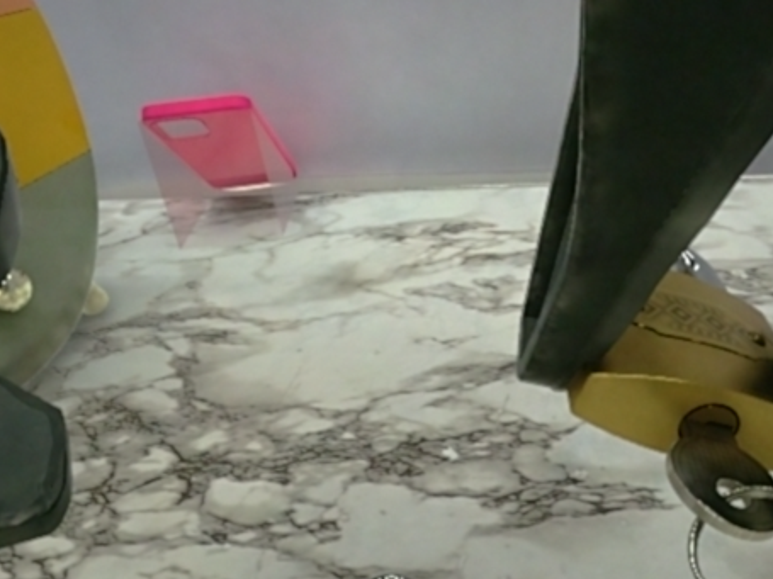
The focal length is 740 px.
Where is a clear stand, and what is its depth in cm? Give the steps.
Pixel: (230, 167)
Edge pixels: (210, 112), (229, 243)
Span in the image = √((229 - 210)² + (243 - 112)²) = 132 px
Real span ≈ 9.4 cm
Distance = focal length × real span / span in the image = 740 × 9.4 / 132 = 52.7 cm
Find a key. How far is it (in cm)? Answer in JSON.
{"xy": [722, 457], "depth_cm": 9.3}
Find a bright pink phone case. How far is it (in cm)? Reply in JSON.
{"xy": [163, 107], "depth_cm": 48.9}
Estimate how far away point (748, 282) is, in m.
0.408
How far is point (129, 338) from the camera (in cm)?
42.7
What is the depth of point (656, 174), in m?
0.071
